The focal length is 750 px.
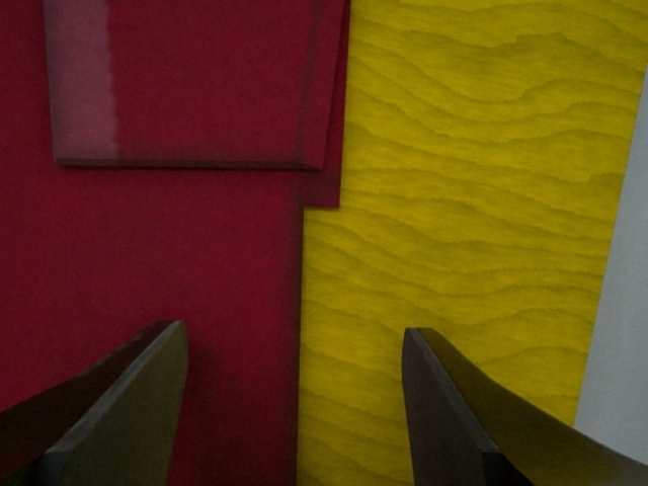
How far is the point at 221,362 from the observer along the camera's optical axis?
164 millimetres

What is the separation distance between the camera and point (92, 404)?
9.6cm

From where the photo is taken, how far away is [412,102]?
172mm

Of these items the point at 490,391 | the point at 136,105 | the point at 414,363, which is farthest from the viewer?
the point at 136,105

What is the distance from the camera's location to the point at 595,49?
6.82 inches

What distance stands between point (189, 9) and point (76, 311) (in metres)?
0.070

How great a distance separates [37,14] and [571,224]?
0.129 m

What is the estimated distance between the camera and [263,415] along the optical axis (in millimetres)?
164

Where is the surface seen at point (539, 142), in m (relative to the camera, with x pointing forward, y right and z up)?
(0.172, 0.049, 0.023)

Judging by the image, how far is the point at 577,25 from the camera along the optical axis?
17.4cm

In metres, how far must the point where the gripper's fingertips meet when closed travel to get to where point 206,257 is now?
0.034

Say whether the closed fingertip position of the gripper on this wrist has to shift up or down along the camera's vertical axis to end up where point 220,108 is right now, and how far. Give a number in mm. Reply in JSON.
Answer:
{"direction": "up", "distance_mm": 42}

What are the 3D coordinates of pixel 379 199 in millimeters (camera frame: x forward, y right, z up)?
(171, 13, 10)

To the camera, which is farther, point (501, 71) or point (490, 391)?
point (501, 71)

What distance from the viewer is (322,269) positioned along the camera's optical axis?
0.170 meters

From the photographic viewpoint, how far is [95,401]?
97 mm

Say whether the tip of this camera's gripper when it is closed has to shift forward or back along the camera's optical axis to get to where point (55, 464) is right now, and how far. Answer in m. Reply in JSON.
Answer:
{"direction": "back", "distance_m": 0.060}

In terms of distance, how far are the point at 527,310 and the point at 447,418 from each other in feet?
0.247

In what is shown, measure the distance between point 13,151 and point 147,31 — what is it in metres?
0.040

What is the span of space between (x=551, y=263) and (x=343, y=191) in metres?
0.050

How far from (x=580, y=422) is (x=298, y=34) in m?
0.166

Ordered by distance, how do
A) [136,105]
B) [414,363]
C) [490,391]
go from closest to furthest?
[490,391] → [414,363] → [136,105]

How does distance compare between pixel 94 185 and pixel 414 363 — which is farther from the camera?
pixel 94 185

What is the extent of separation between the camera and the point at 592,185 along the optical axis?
0.562ft

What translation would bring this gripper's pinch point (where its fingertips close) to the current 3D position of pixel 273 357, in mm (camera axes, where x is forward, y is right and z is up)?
(25, -5, -12)

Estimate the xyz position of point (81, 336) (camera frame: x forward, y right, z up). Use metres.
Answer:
(0.164, -0.053, -0.020)
